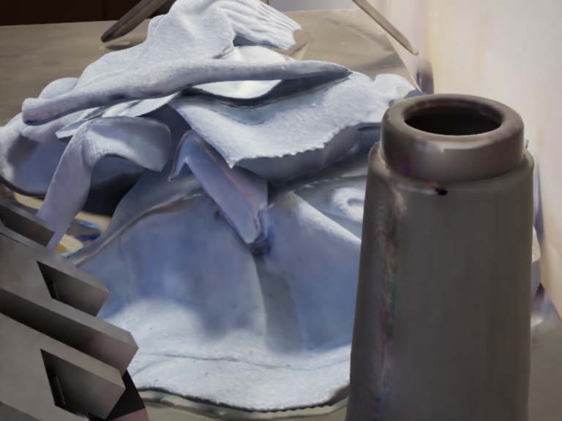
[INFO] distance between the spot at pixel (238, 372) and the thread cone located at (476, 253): 14.0cm
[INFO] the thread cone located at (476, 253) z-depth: 28.4cm
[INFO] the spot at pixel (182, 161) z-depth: 44.7cm
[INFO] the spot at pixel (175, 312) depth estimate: 43.2cm
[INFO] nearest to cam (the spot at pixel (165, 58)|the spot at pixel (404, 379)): The spot at pixel (404, 379)
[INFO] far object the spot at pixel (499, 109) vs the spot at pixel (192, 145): The spot at pixel (192, 145)
